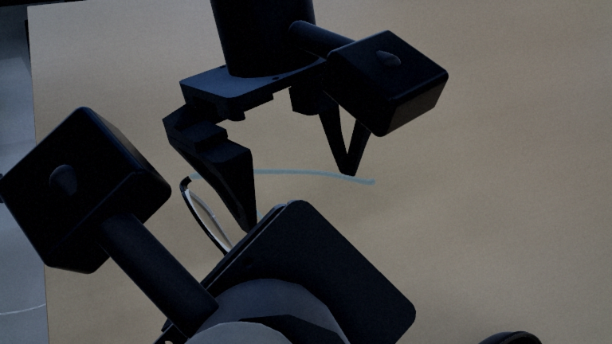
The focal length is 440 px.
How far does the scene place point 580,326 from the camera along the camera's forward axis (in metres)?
0.37

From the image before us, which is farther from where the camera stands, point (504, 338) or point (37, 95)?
point (37, 95)

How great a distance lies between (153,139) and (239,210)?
208 mm

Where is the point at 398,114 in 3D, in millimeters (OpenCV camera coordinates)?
(39, -25, 187)

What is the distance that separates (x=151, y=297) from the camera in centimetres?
13.5

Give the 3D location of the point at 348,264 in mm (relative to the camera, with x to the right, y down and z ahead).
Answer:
(16, 34, 163)

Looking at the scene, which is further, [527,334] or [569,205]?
[569,205]

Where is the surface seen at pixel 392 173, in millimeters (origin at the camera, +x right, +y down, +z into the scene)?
(88, 2, 448)

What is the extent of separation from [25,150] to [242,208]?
4.287 ft

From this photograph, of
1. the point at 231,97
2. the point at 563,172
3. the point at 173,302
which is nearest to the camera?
the point at 173,302

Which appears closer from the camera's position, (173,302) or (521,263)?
(173,302)

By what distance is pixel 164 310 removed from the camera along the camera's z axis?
0.439 feet

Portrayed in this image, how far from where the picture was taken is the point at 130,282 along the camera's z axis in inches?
13.78

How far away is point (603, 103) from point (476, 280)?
339 mm

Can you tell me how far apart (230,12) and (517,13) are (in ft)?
1.92

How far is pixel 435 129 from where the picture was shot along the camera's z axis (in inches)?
19.47

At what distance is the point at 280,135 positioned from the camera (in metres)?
0.46

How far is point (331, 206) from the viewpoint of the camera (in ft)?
1.36

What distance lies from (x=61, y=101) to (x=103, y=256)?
14.57 inches

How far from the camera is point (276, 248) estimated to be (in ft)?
0.53

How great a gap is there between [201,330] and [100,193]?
0.05 metres

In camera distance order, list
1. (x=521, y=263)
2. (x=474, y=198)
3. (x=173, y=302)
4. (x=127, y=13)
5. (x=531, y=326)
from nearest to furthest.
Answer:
(x=173, y=302) → (x=531, y=326) → (x=521, y=263) → (x=474, y=198) → (x=127, y=13)

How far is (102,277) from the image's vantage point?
35.0 cm
